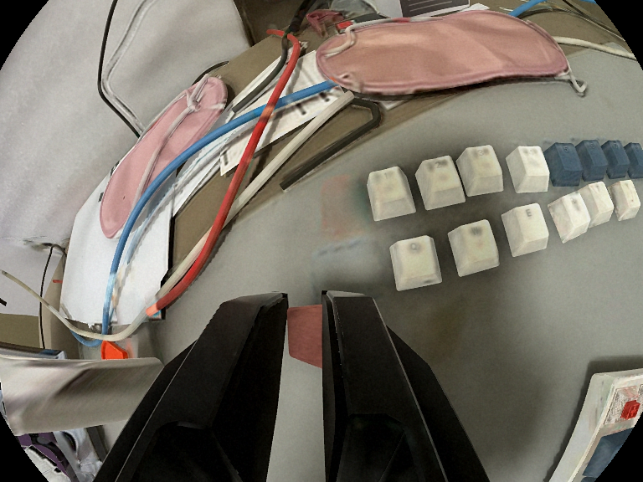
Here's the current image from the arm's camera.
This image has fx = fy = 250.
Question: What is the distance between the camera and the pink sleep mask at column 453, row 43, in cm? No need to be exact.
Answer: About 10 centimeters.

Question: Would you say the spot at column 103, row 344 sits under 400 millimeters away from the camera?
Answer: Yep.

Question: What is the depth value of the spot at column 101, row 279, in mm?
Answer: About 166 millimeters.

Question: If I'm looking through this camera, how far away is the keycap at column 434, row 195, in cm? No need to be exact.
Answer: About 9 centimeters.

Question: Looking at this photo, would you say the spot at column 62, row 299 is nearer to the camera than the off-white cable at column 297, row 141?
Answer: Nope.

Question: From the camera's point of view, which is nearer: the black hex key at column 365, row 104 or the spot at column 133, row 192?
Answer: The black hex key at column 365, row 104.

